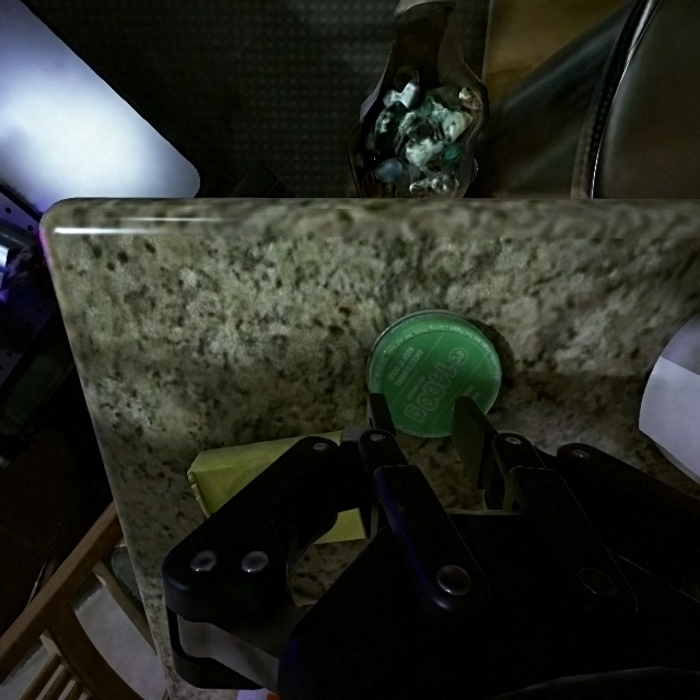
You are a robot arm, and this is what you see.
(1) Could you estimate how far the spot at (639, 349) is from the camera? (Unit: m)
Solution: 0.214
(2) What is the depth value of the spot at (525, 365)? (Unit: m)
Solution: 0.219
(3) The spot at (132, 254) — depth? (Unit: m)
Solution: 0.201
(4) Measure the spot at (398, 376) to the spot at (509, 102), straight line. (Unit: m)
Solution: 0.830
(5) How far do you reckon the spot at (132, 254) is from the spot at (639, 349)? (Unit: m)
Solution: 0.280
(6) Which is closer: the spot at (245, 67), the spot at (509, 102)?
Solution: spot at (509, 102)
